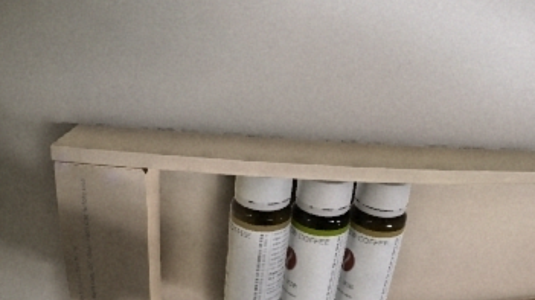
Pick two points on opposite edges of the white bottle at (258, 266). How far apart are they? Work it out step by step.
Actual span ≈ 2.3 cm
Endpoints: (227, 264), (284, 269)
Span in pixels = √((284 − 227)² + (269 − 264)²) = 57 px
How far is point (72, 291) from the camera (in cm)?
17.3
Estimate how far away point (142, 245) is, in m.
0.17
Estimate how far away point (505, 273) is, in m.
0.21
